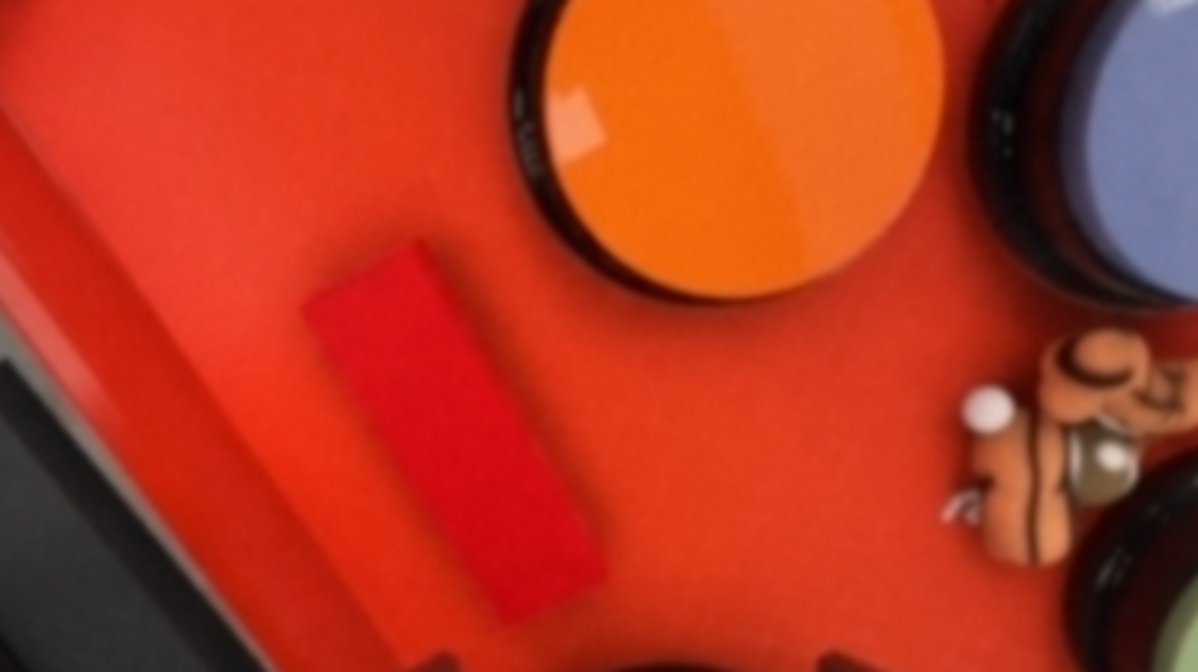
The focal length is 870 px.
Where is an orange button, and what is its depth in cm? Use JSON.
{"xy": [805, 100], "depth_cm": 14.7}
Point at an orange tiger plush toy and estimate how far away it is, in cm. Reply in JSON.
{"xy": [1026, 491], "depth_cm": 19.2}
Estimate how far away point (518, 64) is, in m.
0.169
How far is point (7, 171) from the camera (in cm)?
17.8
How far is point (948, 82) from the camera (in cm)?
18.5
